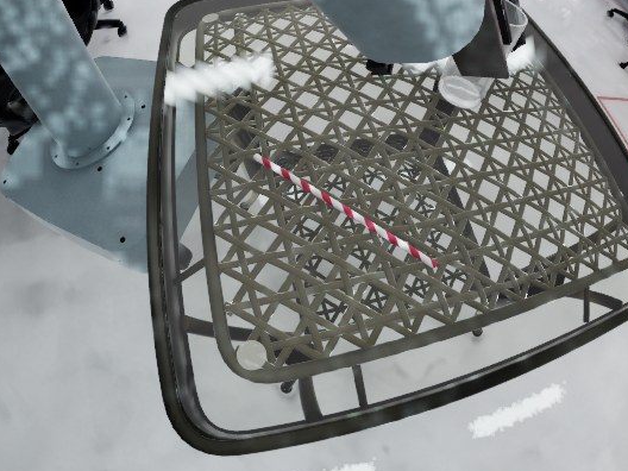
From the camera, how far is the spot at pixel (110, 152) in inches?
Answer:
28.1 inches
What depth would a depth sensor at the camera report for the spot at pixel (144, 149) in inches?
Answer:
28.4 inches
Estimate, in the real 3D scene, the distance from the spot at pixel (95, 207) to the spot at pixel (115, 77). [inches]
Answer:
16.1 inches
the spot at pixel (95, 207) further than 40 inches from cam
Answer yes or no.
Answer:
No
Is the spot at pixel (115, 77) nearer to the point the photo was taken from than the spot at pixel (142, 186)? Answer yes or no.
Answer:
No
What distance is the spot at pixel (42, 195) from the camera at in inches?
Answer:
26.7 inches
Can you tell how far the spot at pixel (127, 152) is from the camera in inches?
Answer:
28.3 inches
